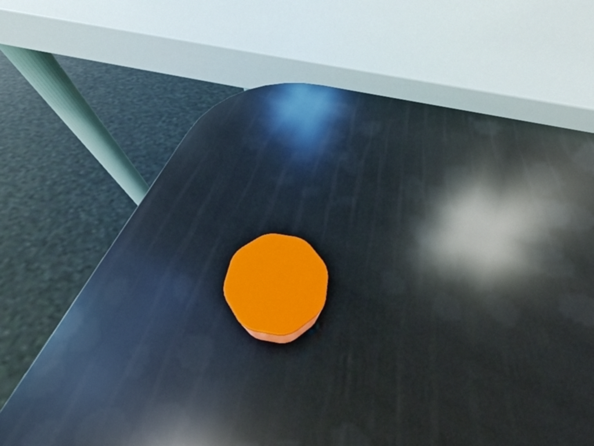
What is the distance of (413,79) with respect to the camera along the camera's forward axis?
0.480ft

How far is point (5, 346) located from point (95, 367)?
1027mm

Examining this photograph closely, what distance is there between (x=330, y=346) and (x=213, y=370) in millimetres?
38

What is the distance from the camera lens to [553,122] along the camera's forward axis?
0.484 ft

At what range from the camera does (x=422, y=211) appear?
0.116 m

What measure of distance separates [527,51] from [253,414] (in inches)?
9.53

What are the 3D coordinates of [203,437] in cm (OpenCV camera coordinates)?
(-2.6, 6.1, 7.5)

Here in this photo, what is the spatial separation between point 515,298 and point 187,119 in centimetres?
135.6

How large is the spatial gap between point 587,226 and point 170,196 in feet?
0.601

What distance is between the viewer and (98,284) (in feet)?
0.313

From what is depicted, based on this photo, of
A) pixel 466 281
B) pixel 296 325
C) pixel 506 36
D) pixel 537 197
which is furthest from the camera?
pixel 506 36

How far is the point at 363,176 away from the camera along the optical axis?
12.5 centimetres

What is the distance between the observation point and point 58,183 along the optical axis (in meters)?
1.008

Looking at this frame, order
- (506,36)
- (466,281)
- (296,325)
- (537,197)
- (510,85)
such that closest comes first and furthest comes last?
(296,325) < (466,281) < (537,197) < (510,85) < (506,36)

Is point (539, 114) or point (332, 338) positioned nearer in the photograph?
point (332, 338)

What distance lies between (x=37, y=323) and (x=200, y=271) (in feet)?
3.307

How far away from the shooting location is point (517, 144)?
13.9 centimetres

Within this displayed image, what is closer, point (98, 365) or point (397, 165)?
point (98, 365)

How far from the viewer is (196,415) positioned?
0.077 metres

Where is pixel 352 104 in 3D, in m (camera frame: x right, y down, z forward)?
(0.032, -0.068, 0.151)

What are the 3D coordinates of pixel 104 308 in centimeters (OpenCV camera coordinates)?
(-6.7, 3.0, 9.1)

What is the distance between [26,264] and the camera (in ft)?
2.772

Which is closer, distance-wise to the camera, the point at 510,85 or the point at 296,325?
the point at 296,325
